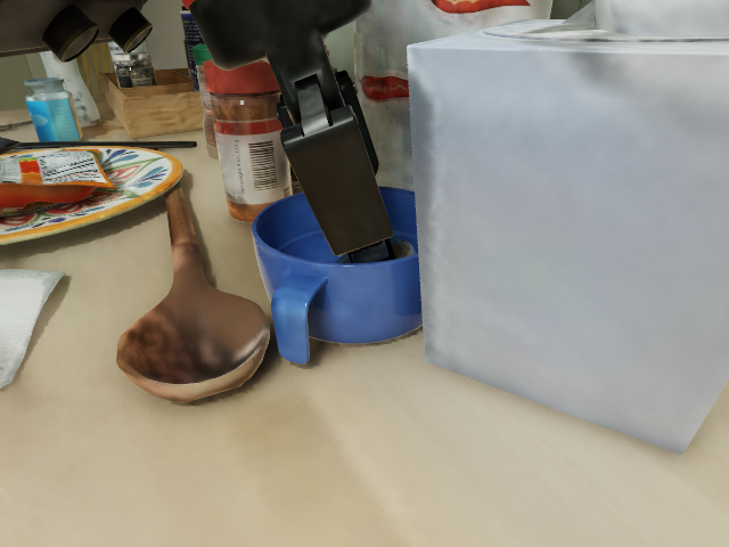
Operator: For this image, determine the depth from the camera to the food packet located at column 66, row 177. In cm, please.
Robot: approximately 38.2 centimetres
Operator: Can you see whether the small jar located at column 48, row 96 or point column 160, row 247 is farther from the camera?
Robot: the small jar located at column 48, row 96
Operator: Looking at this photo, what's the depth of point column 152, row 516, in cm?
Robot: approximately 15.6 centimetres
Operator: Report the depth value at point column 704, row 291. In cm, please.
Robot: approximately 13.2 centimetres
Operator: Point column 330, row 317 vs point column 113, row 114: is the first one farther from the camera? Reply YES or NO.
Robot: NO
